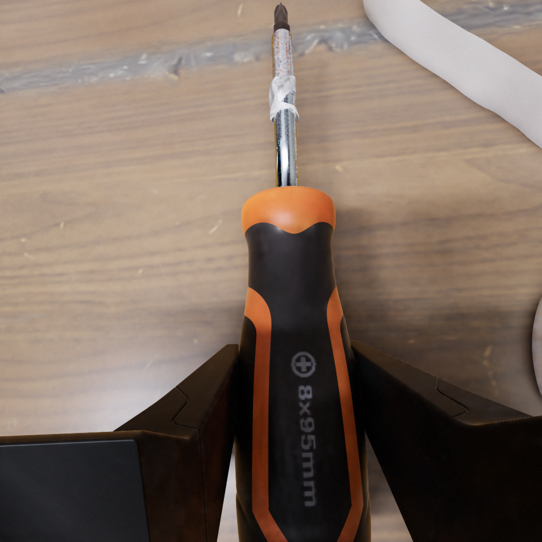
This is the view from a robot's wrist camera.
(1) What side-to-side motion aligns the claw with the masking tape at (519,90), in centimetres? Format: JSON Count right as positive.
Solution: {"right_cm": 10.5}
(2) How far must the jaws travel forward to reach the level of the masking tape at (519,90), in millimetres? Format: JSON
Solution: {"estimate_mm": 51}
